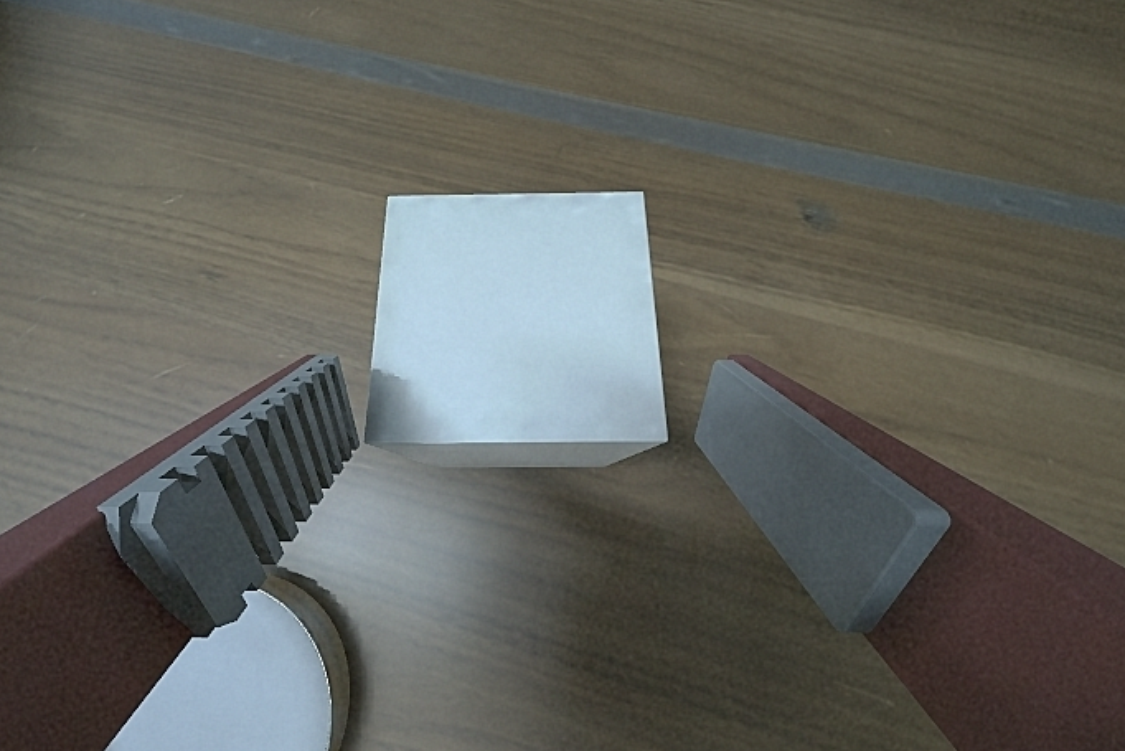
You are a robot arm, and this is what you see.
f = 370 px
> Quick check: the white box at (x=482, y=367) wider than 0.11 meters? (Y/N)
N
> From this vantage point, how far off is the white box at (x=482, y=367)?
0.084 meters
